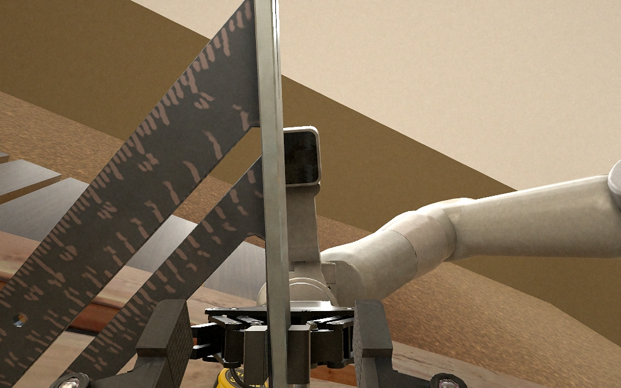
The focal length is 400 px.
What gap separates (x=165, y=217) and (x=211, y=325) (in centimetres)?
6.7

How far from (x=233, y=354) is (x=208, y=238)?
5.6cm

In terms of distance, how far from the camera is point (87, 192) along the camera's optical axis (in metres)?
0.144

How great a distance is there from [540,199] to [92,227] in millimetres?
510

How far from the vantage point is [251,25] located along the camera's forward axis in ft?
0.445

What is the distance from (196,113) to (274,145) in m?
0.031

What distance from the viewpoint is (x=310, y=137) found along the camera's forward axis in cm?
29.1

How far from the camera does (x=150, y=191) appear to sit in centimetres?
14.3

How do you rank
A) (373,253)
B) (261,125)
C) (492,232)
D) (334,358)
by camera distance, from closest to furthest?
1. (261,125)
2. (334,358)
3. (373,253)
4. (492,232)

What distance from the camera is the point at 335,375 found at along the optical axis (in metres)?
0.660

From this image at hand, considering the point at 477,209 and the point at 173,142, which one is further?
the point at 477,209

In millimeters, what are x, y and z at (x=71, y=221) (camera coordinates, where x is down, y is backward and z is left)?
(10, -146, 87)

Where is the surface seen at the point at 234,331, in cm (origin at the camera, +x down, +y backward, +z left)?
(5.8, -16.9, 3.2)

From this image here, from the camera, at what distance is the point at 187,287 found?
0.484 ft

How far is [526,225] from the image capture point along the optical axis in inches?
19.92

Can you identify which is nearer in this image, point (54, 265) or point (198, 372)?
point (54, 265)

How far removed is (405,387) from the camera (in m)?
0.093

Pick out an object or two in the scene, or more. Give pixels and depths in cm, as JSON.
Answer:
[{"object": "grey metal speed square", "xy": [173, 157], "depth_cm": 14.2}]
